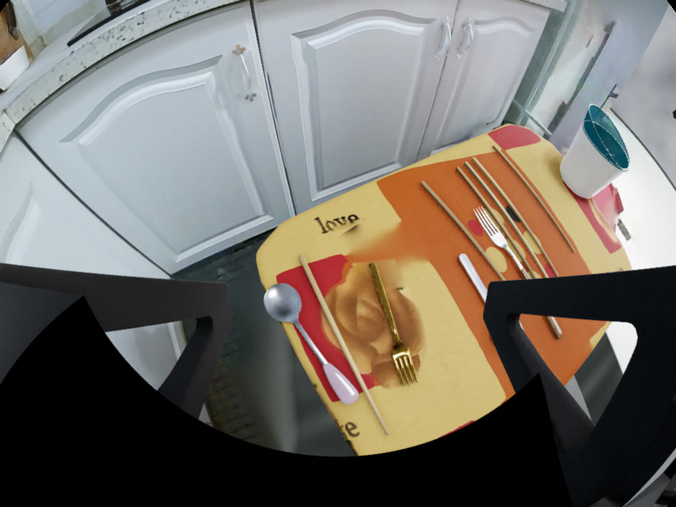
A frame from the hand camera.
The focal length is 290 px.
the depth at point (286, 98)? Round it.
50 cm
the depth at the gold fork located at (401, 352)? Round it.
30 cm
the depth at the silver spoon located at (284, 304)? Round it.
32 cm
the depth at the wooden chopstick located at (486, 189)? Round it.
39 cm
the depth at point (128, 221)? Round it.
54 cm
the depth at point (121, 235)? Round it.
56 cm
